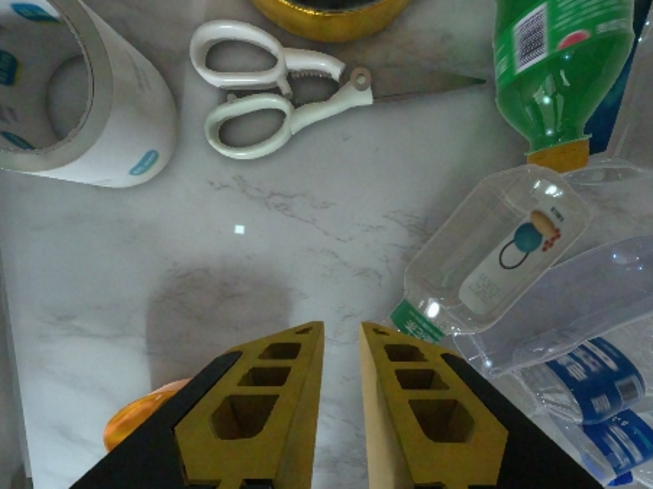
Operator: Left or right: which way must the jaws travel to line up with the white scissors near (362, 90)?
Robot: right
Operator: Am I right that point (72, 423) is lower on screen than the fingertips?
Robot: yes
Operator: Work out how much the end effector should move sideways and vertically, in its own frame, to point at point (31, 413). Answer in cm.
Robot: left 27.3 cm / down 13.4 cm
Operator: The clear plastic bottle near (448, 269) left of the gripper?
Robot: no
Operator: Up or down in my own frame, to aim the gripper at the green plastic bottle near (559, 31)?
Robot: up
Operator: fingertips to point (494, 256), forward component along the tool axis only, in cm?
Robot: approximately 4.1 cm
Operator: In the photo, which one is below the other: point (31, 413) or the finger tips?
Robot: point (31, 413)
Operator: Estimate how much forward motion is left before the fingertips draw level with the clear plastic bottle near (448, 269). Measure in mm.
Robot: approximately 41 mm
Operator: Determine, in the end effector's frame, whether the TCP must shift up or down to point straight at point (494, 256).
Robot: up
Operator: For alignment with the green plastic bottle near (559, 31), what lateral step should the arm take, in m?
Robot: right 0.116 m
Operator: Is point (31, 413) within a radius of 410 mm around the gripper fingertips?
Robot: yes
